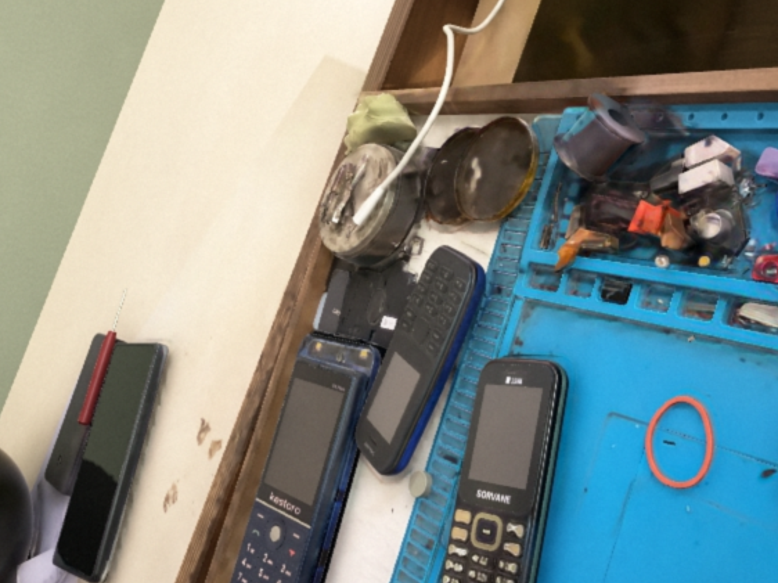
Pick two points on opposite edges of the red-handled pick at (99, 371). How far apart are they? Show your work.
Physical size ≈ 11.1 cm
Edge pixels: (83, 425), (126, 289)
Size in the image = √((126 − 83)² + (425 − 289)²) = 143 px
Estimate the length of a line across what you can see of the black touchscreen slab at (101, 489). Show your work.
Physical size ≈ 16.9 cm
Edge pixels: (77, 575), (144, 342)
Size in the image = √((144 − 77)² + (575 − 342)²) = 242 px
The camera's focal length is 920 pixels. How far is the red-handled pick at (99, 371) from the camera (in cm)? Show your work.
Distance = focal length × physical size ÷ size in the image = 920 × 11.1 ÷ 143 = 71.4 cm
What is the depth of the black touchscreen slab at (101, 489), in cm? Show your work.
Distance = focal length × physical size ÷ size in the image = 920 × 16.9 ÷ 242 = 64.2 cm
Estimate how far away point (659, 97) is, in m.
0.359
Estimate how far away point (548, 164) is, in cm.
40.7
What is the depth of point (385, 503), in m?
0.437
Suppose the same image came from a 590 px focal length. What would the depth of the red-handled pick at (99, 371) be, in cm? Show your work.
Distance = focal length × physical size ÷ size in the image = 590 × 11.1 ÷ 143 = 45.8 cm
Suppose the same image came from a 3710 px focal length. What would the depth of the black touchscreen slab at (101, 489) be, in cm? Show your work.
Distance = focal length × physical size ÷ size in the image = 3710 × 16.9 ÷ 242 = 259.1 cm
